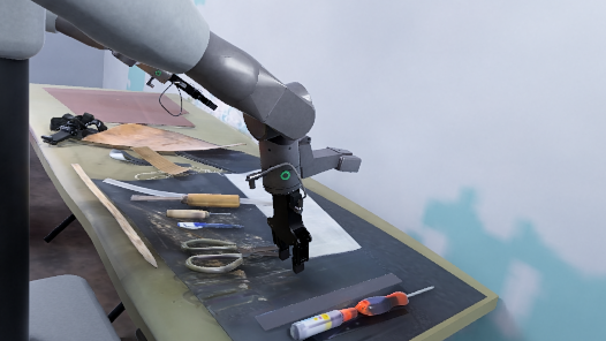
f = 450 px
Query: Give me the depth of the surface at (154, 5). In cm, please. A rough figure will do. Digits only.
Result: 42
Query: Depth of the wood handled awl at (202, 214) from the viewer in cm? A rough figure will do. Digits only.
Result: 103
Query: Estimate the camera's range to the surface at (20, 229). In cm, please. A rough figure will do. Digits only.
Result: 85
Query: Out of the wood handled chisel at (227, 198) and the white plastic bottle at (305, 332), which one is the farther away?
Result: wood handled chisel
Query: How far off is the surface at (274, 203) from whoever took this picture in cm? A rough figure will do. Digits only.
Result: 70
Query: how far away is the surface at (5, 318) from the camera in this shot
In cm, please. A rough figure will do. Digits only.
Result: 87
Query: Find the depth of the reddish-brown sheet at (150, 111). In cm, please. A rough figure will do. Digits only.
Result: 189
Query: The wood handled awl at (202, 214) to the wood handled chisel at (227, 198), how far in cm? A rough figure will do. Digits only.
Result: 9
